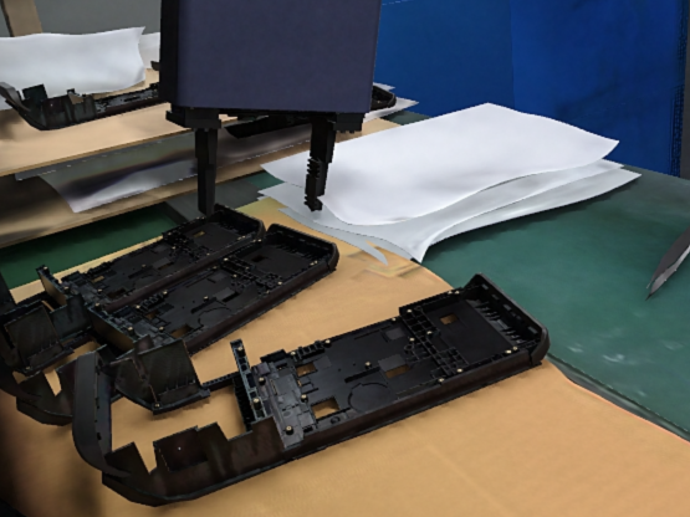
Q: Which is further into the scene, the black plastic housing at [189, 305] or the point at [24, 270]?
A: the point at [24, 270]
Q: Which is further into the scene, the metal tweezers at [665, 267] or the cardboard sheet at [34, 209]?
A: the cardboard sheet
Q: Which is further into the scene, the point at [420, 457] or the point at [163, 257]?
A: the point at [163, 257]
